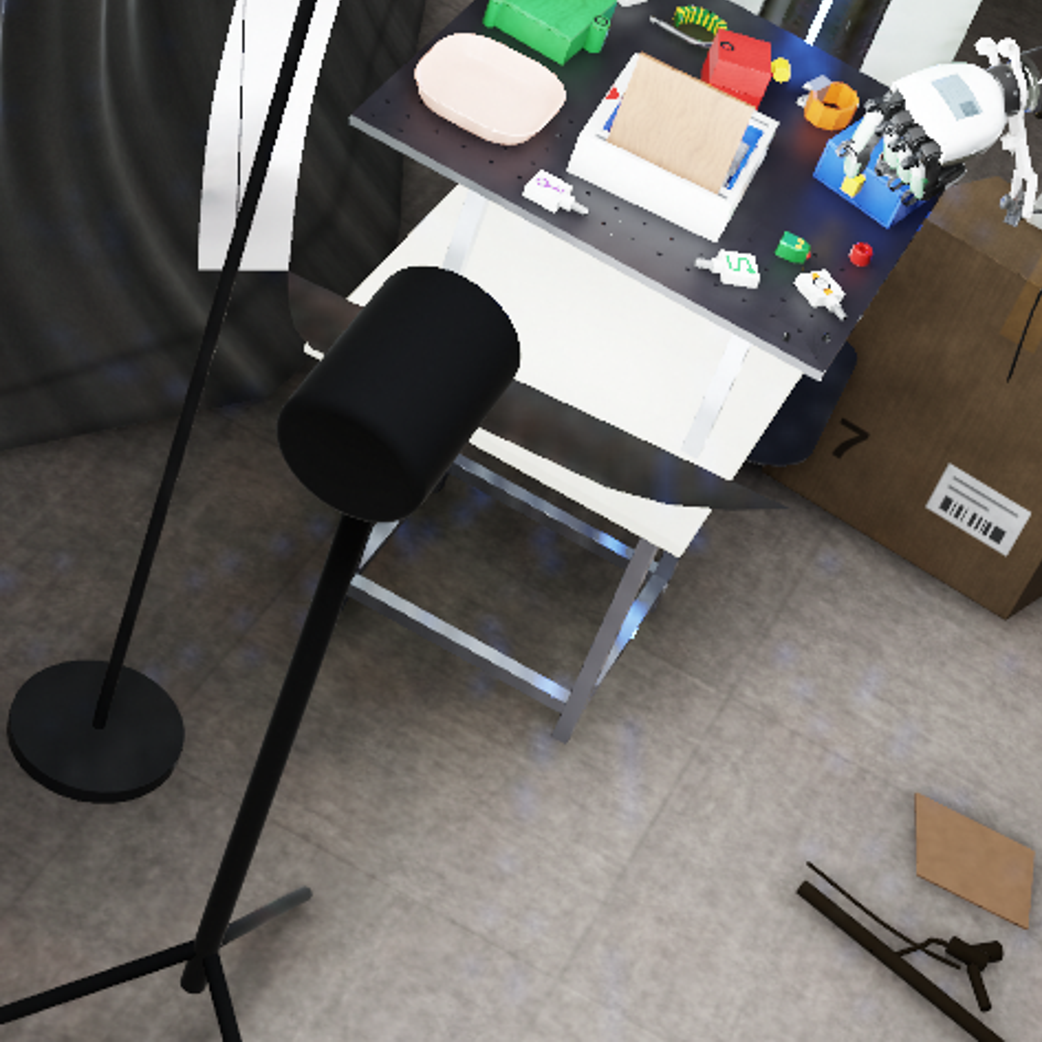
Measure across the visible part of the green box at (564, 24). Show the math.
Real size ≈ 12.4 cm
Opposite edges: (484, 24), (610, 24)
Apparent size = 610 − 484 = 126 px
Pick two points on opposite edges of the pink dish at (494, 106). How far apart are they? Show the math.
Real size ≈ 13.2 cm
Opposite edges: (425, 57), (550, 119)
Apparent size = √((550 − 425)² + (119 − 57)²) = 140 px
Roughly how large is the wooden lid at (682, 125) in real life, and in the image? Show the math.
Real size ≈ 11.5 cm
Opposite edges: (623, 97), (735, 150)
Apparent size = √((735 − 623)² + (150 − 97)²) = 124 px
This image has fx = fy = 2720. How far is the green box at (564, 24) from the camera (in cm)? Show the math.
Distance from the camera = focal length × real size ÷ apparent size = 2720 × 12.4 ÷ 126 = 267.7 cm
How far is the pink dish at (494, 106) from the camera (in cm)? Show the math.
Distance from the camera = focal length × real size ÷ apparent size = 2720 × 13.2 ÷ 140 = 256.5 cm
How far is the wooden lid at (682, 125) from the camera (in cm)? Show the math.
Distance from the camera = focal length × real size ÷ apparent size = 2720 × 11.5 ÷ 124 = 252.3 cm
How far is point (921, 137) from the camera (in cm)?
246.2
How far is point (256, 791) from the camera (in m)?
2.258
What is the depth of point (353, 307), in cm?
265.4
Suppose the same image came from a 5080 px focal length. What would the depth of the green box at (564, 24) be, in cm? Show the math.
Distance from the camera = focal length × real size ÷ apparent size = 5080 × 12.4 ÷ 126 = 499.9 cm
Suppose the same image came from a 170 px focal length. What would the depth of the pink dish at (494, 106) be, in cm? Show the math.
Distance from the camera = focal length × real size ÷ apparent size = 170 × 13.2 ÷ 140 = 16.0 cm
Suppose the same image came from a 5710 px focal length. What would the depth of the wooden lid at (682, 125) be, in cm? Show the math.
Distance from the camera = focal length × real size ÷ apparent size = 5710 × 11.5 ÷ 124 = 529.6 cm
